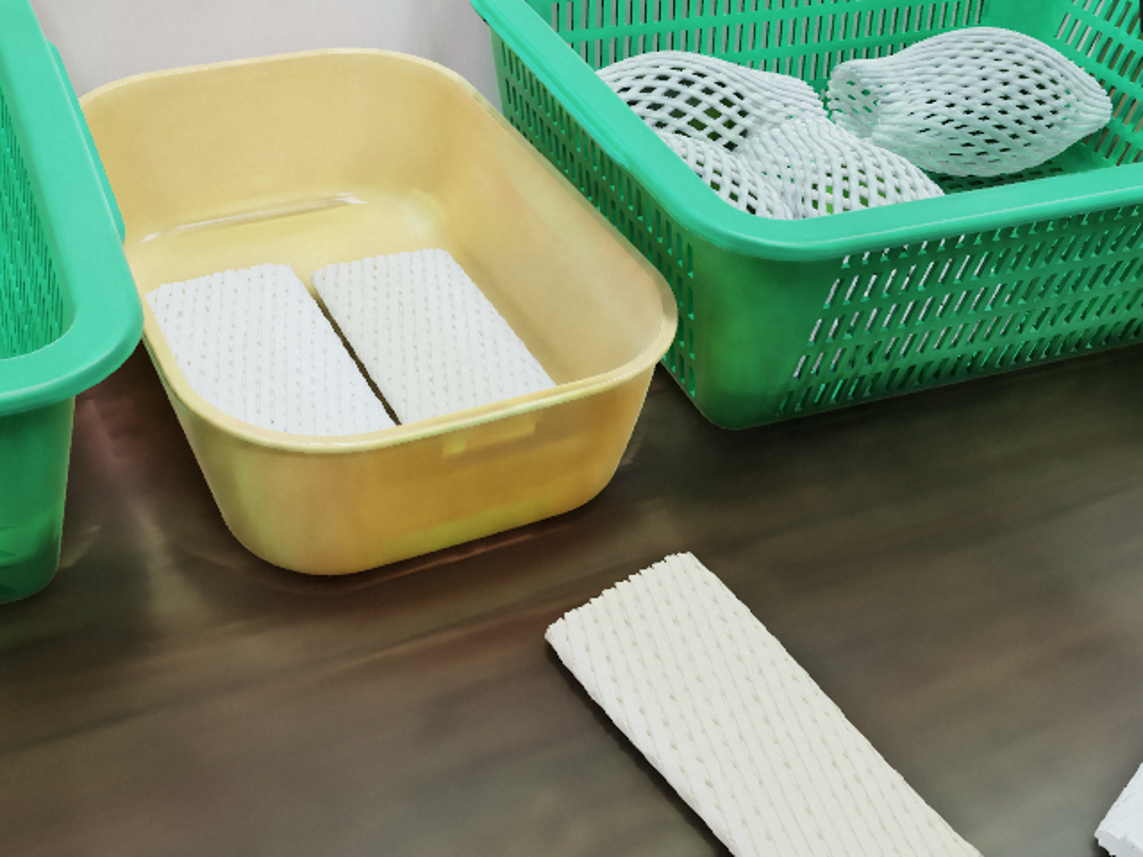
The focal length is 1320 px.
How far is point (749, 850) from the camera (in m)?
0.33
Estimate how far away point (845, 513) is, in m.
0.45
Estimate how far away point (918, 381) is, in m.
0.49
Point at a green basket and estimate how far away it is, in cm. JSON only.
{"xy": [15, 154], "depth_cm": 42.6}
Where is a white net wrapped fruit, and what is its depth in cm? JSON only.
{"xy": [979, 124], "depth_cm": 58.8}
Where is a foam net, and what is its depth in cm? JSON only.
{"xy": [768, 766], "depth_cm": 35.0}
